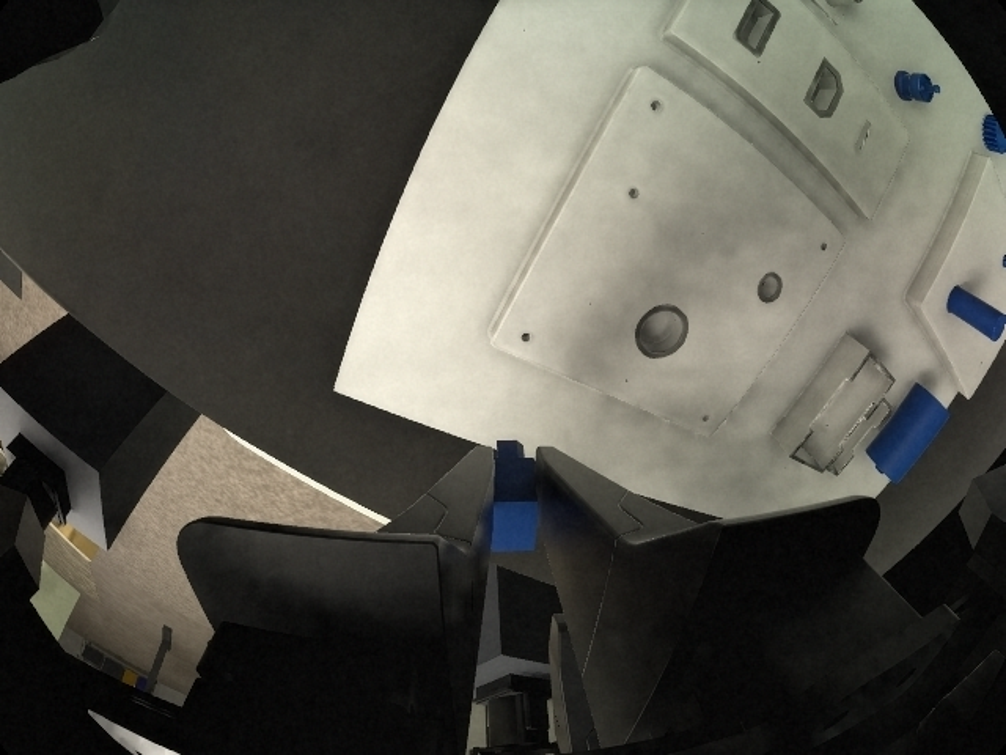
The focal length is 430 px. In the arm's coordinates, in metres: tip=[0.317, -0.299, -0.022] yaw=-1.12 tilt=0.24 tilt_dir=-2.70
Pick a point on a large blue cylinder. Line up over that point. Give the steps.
Large blue cylinder: pixel (907, 433)
Spot straight below the gripper: (499, 354)
Error right in the picture ≈ 0.246 m
Error up in the picture ≈ -0.034 m
Picture right, in the arm's axes = (cos(yaw), sin(yaw)) = (cos(-1.12), sin(-1.12)) = (0.436, -0.900)
Picture up, in the arm's axes = (-sin(yaw), cos(yaw)) = (0.900, 0.436)
Move = error right · picture right + error up · picture up = 0.246 · (0.436, -0.900) + (-0.034) · (0.900, 0.436) = (0.077, -0.236) m
New position = tip + move = (0.317, -0.299) + (0.077, -0.236) = (0.394, -0.535) m
Length of the move = √(0.077² + (-0.236)²) = 0.248 m
Lined up before moving (within 0.02 m)? 0.248 ≥ 0.02, so no
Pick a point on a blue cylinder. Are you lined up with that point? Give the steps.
Blue cylinder: pixel (969, 309)
Spot straight below the gripper: (499, 354)
Error right in the picture ≈ 0.241 m
Error up in the picture ≈ 0.051 m
Picture right, in the arm's axes = (cos(yaw), sin(yaw)) = (cos(-1.12), sin(-1.12)) = (0.436, -0.900)
Picture up, in the arm's axes = (-sin(yaw), cos(yaw)) = (0.900, 0.436)
Move = error right · picture right + error up · picture up = 0.241 · (0.436, -0.900) + 0.051 · (0.900, 0.436) = (0.151, -0.195) m
New position = tip + move = (0.317, -0.299) + (0.151, -0.195) = (0.468, -0.494) m
Length of the move = √(0.151² + (-0.195)²) = 0.247 m
Lined up (within 0.02 m)? 0.247 ≥ 0.02, so no
